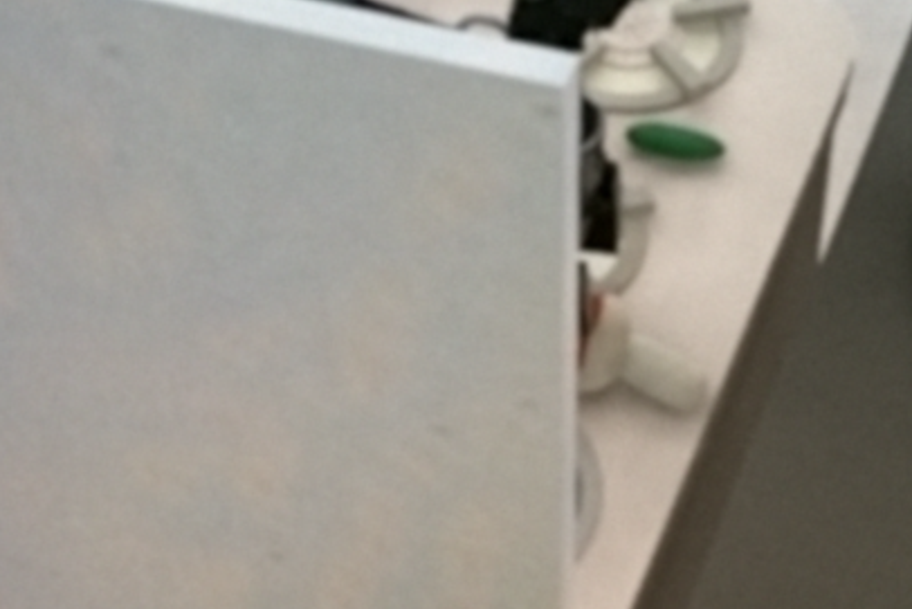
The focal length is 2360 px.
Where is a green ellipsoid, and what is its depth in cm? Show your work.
Position in the image: (639, 135)
Opposite edges: (624, 133), (725, 150)
Size in pixels = sqrt((725 - 624)^2 + (150 - 133)^2) = 102 px
Physical size ≈ 5.6 cm
Depth = focal length * physical size / size in pixels = 2360 * 5.6 / 102 = 129.6 cm
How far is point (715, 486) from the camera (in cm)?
132.4
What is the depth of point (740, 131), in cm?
132.9
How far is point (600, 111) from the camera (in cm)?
110.3
